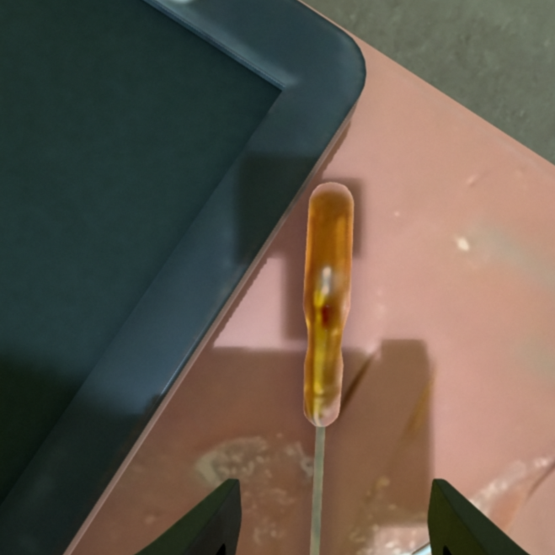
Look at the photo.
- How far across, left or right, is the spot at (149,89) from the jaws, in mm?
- Left: 62 millimetres
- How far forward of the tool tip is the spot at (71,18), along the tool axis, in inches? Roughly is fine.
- 3 inches
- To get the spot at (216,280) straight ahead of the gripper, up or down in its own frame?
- Up
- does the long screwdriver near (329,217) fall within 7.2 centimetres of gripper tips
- No
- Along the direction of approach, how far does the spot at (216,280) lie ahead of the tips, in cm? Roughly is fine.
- 4 centimetres
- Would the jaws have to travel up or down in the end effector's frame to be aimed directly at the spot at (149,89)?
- Up
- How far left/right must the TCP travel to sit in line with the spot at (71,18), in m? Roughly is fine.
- Left: 0.09 metres
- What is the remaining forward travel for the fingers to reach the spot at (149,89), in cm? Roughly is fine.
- 6 centimetres
